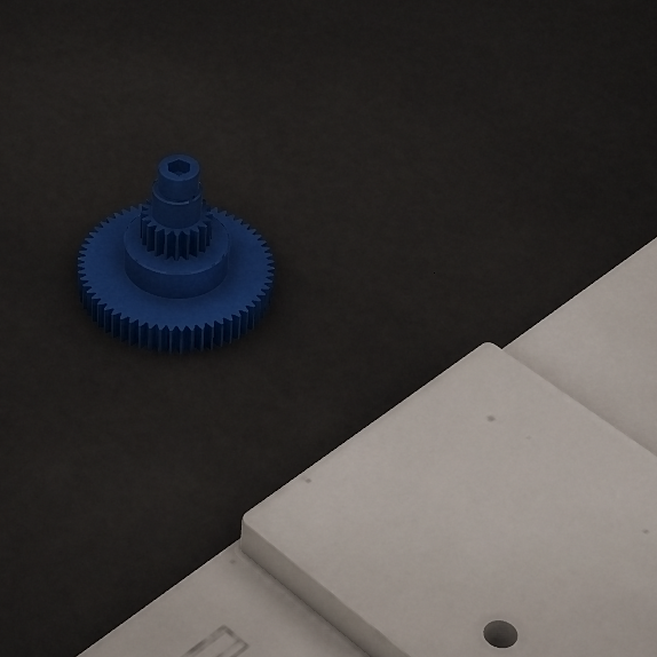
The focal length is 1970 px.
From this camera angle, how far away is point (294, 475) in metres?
0.580

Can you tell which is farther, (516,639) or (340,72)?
(340,72)

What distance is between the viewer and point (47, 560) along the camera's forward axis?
1.805 feet

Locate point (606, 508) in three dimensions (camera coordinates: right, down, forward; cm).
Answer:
(7.8, 5.1, 55.2)

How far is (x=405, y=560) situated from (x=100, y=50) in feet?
0.896

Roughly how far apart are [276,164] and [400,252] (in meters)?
0.060

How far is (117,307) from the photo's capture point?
24.07 inches

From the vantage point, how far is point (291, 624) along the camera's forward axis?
532mm

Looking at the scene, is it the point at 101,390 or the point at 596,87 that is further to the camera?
the point at 596,87

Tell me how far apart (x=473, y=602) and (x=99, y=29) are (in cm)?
30.5

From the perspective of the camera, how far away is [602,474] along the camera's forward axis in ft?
1.843

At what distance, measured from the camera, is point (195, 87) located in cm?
71.3

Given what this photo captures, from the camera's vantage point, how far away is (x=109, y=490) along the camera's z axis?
1.871 feet

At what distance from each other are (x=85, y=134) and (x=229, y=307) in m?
0.109

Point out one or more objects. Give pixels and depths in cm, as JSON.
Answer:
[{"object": "blue cylindrical fastener", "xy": [169, 182], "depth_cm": 59.7}, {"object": "large blue gear", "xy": [181, 310], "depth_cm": 61.2}, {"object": "small blue gear", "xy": [188, 236], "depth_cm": 60.7}]

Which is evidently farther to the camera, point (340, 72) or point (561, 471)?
point (340, 72)

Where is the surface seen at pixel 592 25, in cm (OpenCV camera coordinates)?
(10.2, -11.7, 76.1)

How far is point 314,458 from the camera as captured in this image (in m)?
0.585
